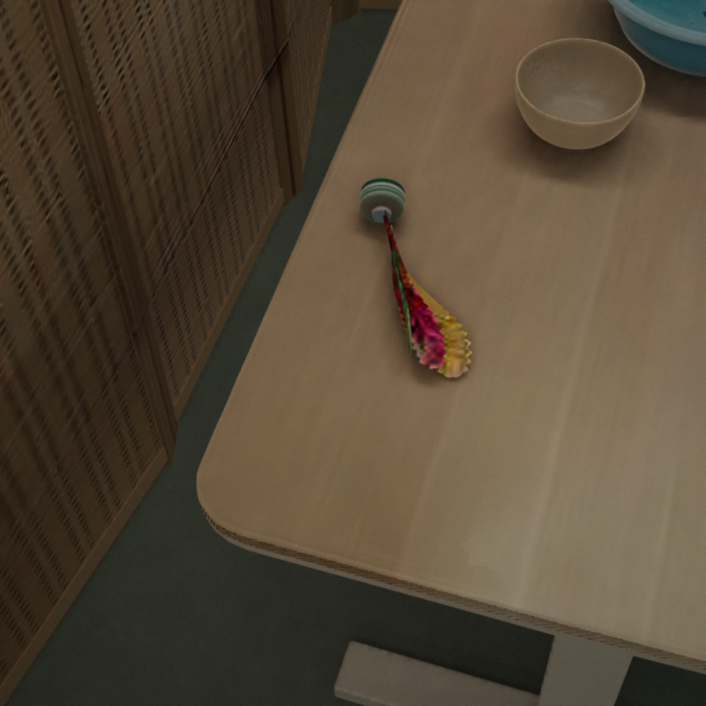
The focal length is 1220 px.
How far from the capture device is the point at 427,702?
152.5 centimetres

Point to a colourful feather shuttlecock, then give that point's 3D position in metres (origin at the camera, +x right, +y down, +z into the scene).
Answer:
[439, 329], at (0.071, -0.019, 1.001)

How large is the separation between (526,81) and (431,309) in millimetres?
272

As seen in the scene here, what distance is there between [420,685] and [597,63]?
0.80 metres

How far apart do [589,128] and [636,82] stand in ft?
0.28

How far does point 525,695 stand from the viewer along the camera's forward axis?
5.008ft

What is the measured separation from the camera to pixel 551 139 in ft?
3.67

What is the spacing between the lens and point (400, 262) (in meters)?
1.04

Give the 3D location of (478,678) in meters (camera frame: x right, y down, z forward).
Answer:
(0.159, 0.411, 1.542)

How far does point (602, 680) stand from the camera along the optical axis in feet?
4.25

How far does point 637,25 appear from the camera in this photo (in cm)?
118.1

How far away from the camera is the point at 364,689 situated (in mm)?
1538

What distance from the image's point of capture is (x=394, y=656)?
156.2 cm

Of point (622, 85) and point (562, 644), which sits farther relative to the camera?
point (562, 644)

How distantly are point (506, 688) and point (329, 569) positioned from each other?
700 millimetres

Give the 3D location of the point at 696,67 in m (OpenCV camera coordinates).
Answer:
(0.331, -0.275, 1.179)

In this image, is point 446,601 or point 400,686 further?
point 400,686

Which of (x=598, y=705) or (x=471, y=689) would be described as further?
(x=471, y=689)

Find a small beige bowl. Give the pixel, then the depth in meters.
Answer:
(571, 101), 1.175 meters
